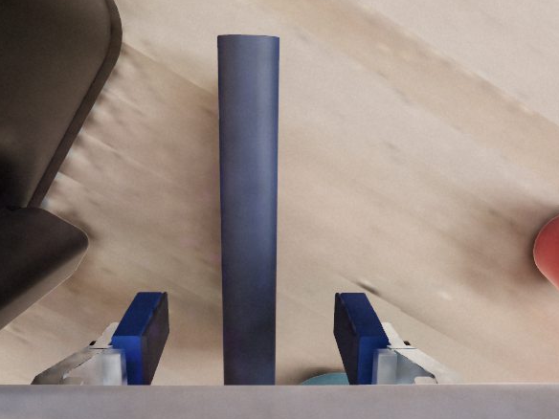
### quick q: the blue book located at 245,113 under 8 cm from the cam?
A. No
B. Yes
A

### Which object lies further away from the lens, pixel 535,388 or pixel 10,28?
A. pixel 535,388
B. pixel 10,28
B

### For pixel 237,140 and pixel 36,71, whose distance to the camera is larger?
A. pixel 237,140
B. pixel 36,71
B

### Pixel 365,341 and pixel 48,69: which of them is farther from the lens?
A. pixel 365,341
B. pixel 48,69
B

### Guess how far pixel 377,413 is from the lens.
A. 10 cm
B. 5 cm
A

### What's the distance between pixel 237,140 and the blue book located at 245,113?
1 cm.

